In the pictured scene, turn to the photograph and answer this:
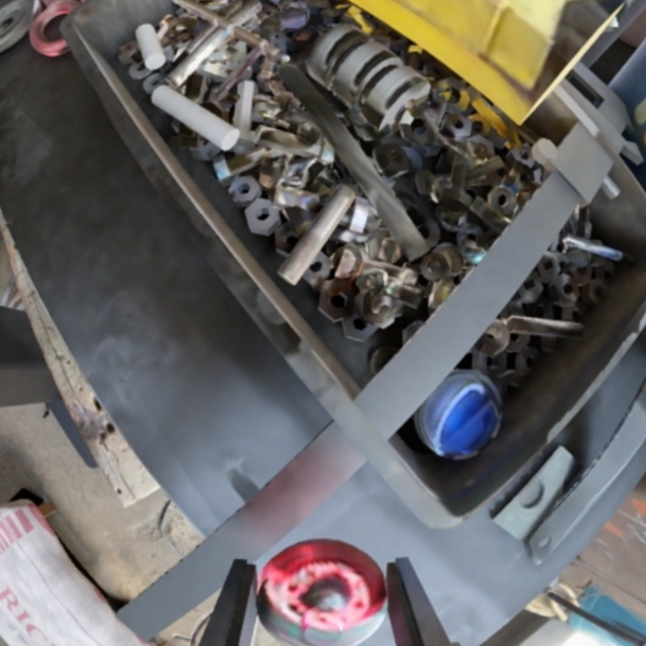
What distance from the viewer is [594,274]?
0.630 ft

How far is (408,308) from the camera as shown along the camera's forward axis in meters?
0.19

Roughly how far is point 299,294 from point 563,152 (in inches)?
5.99

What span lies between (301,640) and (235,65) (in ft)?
0.87

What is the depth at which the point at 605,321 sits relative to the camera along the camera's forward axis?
0.16 meters

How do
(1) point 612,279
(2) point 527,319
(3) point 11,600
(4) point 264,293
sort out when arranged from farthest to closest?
(3) point 11,600
(1) point 612,279
(2) point 527,319
(4) point 264,293

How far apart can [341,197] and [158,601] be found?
0.20 meters

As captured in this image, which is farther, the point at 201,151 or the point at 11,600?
the point at 11,600

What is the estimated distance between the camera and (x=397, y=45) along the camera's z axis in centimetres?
19.8

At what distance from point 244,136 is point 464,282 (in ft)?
0.42

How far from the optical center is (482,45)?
11.5 centimetres

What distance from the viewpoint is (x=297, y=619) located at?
0.09m

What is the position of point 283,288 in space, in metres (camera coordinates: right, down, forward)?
(-0.019, -0.017, 0.186)

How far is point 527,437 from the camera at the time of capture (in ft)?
0.46

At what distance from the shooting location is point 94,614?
2.237ft

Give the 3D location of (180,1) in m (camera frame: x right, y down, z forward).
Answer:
(-0.094, -0.217, 0.183)

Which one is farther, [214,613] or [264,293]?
[264,293]
